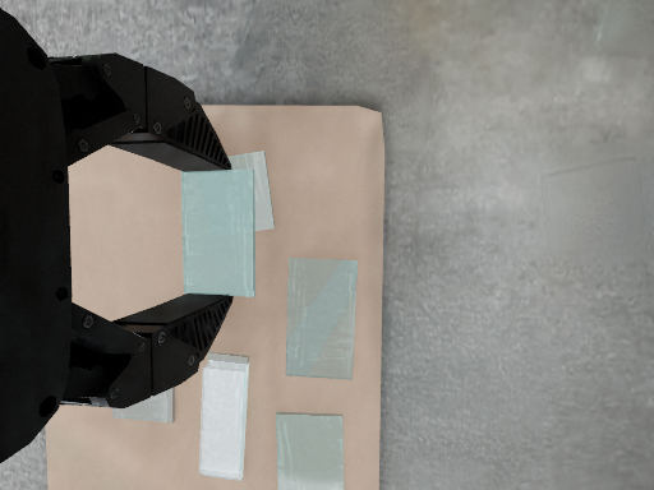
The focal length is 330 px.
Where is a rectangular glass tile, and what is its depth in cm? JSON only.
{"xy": [208, 213], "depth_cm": 19.1}
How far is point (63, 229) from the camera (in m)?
0.07
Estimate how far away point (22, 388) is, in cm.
6.2
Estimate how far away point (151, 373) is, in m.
0.12
